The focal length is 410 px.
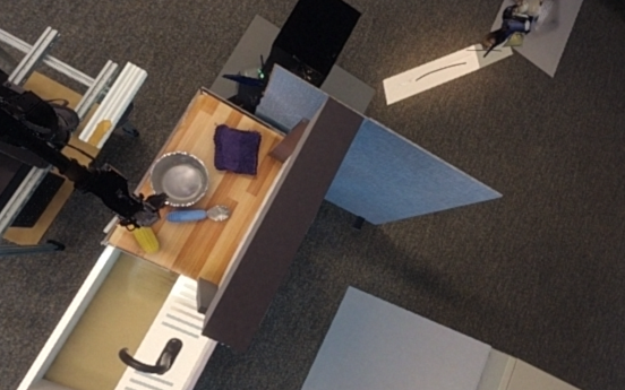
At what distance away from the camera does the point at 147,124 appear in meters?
1.479

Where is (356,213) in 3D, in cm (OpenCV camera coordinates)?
(18.3, 6.8, 154.8)

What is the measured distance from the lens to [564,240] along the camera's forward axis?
178.1 centimetres

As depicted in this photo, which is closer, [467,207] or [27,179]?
[27,179]

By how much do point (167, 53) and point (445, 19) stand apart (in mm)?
1156

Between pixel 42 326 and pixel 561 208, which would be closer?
pixel 42 326

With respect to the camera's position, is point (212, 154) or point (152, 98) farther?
point (152, 98)

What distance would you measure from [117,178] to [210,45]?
39.46 inches

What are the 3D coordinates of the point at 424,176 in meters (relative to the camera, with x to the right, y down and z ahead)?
(0.277, -0.044, 0.955)

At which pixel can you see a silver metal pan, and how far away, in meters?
(164, 174), 0.966 meters

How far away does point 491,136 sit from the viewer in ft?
5.750

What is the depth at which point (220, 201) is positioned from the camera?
0.985m

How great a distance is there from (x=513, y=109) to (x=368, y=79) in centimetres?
71.7

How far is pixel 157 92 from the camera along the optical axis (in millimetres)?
1496

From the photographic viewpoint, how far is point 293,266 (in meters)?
1.527

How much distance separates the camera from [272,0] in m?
1.609

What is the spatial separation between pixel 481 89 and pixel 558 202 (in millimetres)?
651

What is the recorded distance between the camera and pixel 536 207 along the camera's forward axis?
176.6cm
